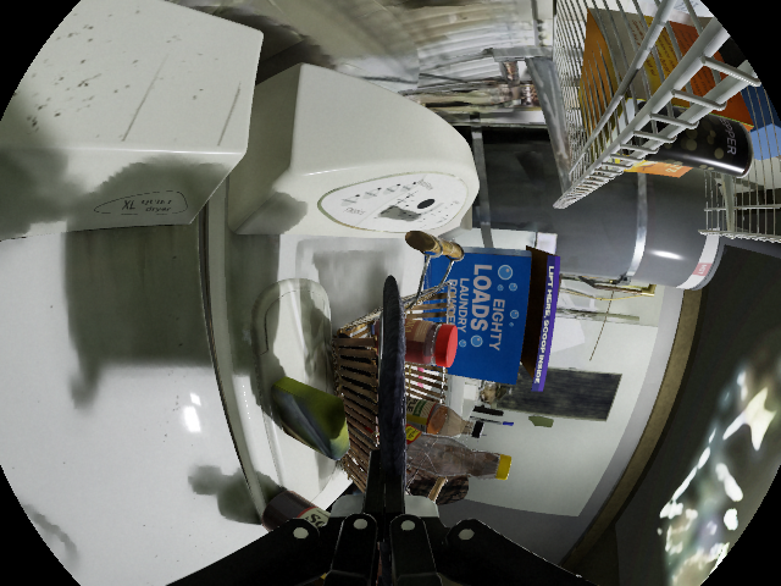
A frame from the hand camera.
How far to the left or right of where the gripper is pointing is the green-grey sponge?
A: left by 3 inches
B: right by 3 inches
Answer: A
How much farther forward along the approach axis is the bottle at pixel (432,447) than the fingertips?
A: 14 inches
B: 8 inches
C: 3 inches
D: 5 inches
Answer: B
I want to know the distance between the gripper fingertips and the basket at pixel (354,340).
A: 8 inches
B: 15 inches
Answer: A
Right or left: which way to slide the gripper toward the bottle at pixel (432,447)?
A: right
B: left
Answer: A
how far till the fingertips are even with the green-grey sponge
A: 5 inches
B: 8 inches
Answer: A
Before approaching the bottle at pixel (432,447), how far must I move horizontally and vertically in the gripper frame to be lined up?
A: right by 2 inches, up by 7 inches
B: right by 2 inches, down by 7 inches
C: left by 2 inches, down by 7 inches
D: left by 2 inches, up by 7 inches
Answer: B
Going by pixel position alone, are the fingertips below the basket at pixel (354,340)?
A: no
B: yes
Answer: B
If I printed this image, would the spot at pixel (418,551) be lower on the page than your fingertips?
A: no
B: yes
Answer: B
